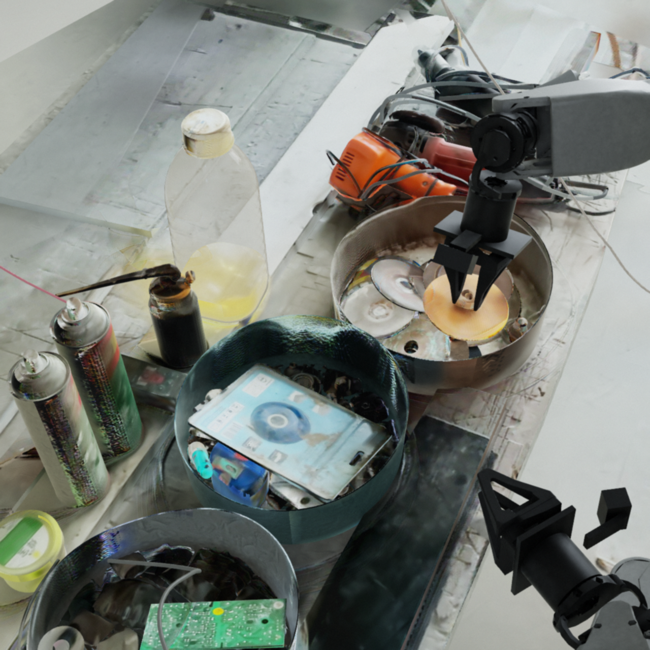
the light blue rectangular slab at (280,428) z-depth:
1.28 m
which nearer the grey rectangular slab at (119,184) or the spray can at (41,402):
the spray can
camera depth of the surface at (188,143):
1.25 m
